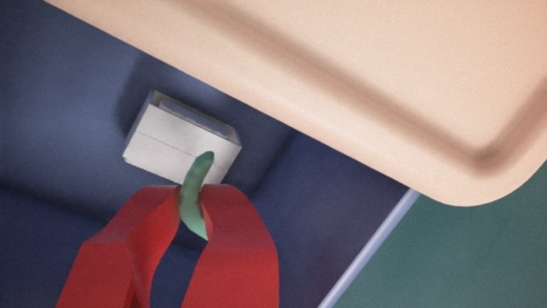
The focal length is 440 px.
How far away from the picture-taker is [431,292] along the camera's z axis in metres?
0.316

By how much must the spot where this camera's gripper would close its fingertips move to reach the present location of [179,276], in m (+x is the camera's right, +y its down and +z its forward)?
(-0.024, 0.034, 0.043)

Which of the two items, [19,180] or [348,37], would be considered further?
[19,180]

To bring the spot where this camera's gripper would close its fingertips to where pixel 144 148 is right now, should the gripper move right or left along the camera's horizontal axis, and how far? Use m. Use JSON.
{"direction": "left", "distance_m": 0.030}

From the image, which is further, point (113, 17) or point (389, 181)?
point (389, 181)

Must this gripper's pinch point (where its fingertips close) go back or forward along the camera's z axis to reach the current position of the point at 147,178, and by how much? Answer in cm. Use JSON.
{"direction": "forward", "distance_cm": 4.3}

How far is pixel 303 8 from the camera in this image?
0.217 ft

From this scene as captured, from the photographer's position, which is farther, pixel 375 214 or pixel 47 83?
pixel 47 83

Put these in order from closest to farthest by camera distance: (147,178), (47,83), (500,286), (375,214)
(375,214) → (47,83) → (147,178) → (500,286)

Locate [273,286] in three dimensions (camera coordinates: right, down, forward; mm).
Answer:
(0, 21, 72)

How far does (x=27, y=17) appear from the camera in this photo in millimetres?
127

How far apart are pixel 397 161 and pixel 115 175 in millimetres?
109

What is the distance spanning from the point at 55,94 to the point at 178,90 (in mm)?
37

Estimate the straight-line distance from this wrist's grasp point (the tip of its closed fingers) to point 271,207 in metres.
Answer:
0.040

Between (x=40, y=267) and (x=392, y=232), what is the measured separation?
21.3 cm

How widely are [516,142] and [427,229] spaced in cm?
22.0

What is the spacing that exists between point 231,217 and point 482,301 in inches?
11.96

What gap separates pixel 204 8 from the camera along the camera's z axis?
61mm

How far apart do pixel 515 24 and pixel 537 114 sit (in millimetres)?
17

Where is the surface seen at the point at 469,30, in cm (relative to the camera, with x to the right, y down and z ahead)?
(3.2, -2.0, 7.3)

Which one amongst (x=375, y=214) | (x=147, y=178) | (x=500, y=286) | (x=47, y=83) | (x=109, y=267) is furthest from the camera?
(x=500, y=286)

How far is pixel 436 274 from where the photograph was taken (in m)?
0.309

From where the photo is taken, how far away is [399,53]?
0.072 m

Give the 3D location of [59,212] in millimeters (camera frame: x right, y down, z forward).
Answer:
(-73, 20, 151)

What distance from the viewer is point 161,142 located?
136 mm

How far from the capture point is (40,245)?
13.5 cm

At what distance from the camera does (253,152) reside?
0.161 m
